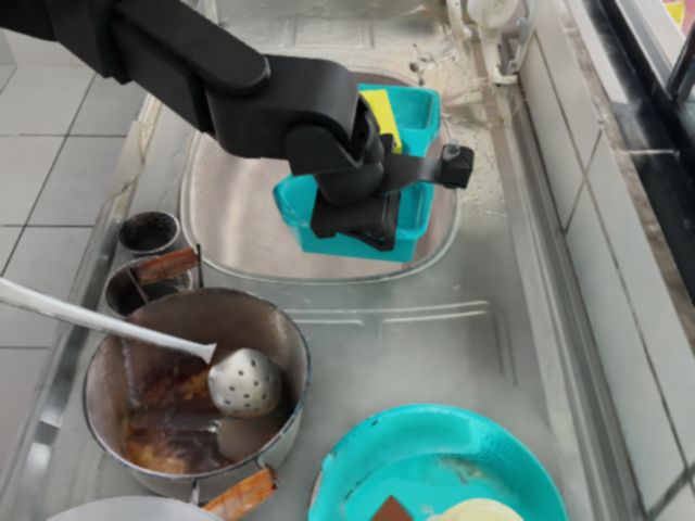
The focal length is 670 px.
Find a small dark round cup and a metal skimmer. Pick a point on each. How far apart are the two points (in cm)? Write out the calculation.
Small dark round cup: pixel (144, 228), depth: about 75.7 cm
Metal skimmer: pixel (239, 375), depth: about 59.7 cm
Difference in the image plane: about 19.1 cm
Depth difference = 75.7 - 59.7 = 16.0 cm
Distance = sqrt(difference in the image plane^2 + depth difference^2) = sqrt(19.1^2 + 16.0^2) = 24.9 cm
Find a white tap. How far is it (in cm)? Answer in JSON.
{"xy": [459, 41], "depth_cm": 86.4}
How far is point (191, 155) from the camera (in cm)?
85.7
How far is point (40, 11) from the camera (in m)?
0.605
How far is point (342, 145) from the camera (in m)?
0.509
